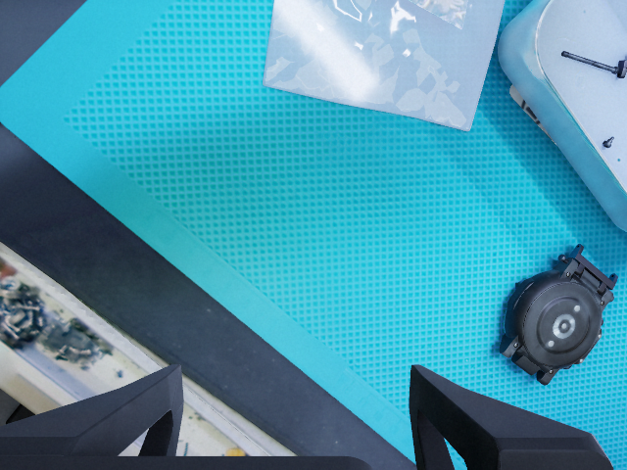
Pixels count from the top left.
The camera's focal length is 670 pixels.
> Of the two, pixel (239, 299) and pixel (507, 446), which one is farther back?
Pixel (239, 299).
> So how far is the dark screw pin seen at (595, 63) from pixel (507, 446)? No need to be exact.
~9 in.
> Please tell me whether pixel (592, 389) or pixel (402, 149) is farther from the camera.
Pixel (592, 389).
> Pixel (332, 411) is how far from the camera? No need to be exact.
~12 in.
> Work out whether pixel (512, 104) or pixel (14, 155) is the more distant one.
Pixel (512, 104).
